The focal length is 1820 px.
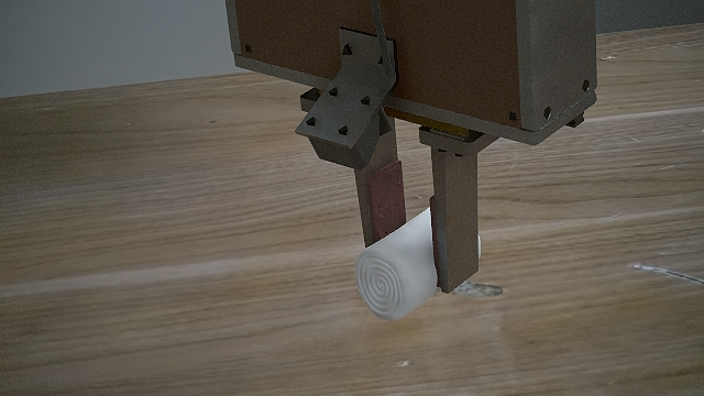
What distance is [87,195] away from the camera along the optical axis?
1.01 metres

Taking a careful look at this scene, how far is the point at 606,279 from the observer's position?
905mm

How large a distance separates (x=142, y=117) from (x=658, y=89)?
0.31 m

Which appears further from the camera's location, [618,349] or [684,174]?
[684,174]

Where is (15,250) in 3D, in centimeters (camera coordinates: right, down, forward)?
(-17.8, 2.8, 96.4)

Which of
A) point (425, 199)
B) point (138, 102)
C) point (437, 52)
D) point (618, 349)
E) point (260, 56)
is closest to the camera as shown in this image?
point (437, 52)

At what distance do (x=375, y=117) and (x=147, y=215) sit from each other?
1.022 feet

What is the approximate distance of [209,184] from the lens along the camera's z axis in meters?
1.01

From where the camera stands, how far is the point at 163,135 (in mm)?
1062

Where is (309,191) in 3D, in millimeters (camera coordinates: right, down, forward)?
(-23, -3, 997)

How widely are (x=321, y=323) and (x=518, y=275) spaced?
10.4cm

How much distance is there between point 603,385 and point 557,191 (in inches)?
6.82

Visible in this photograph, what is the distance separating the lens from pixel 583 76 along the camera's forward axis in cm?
68.9

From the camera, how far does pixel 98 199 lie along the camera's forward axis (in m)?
1.00

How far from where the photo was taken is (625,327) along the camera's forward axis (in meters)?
0.87

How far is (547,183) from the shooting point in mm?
989
